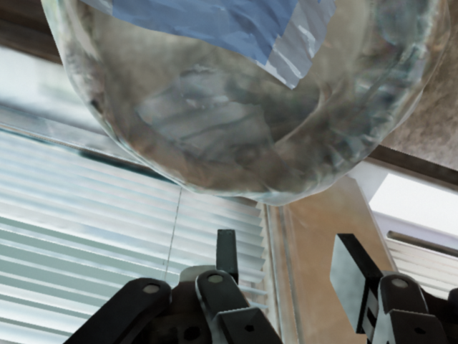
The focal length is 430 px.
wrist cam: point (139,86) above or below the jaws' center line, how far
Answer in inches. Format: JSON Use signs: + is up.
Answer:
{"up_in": 2.0}
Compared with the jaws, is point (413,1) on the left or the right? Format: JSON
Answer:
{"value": "right"}
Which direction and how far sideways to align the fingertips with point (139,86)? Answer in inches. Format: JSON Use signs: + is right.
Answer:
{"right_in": -3.2}
